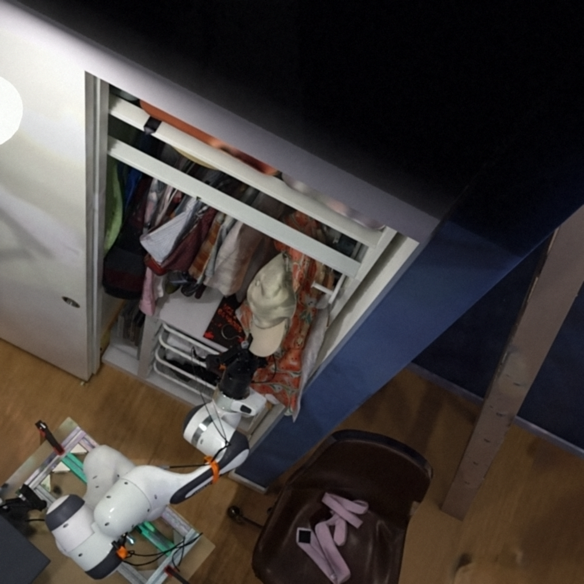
Q1. The beige cap at column 272, row 316: less than 1 m from camera? (Y/N)
A1. N.

Q2. Of the point at column 110, row 50 and the office chair at column 394, row 485, which sits deeper in the scene?
A2. office chair at column 394, row 485

Q3. Check which of the point at column 413, row 453 and the point at column 432, row 121 is farther from the camera.
A3. point at column 413, row 453

Q4. the depth at the pink fabric strip at column 311, row 545? I need it in m. Digits only.
A4. 3.45

Q5. Determine the distance from the point at column 60, row 42 to the beige cap at column 272, row 316. I need it in m. Digits only.
A5. 0.91

